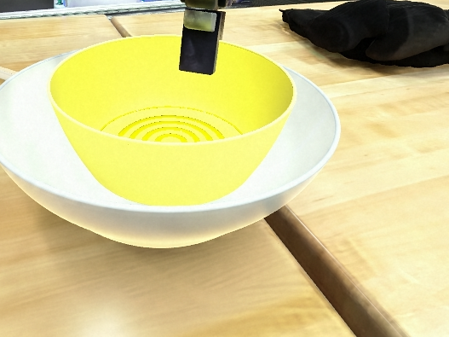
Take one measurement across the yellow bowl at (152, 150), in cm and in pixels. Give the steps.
Physical size: about 9.3 cm
Edges: (58, 120), (286, 120)
Size in the image = 286 - 58 = 228 px
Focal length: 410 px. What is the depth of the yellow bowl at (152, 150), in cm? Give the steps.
Depth = focal length * physical size / size in the image = 410 * 9.3 / 228 = 16.7 cm
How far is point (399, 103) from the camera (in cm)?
39.2
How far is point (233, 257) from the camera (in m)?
0.220
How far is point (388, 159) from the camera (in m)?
0.307
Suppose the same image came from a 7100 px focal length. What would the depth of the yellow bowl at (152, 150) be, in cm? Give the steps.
Depth = focal length * physical size / size in the image = 7100 * 9.3 / 228 = 289.6 cm
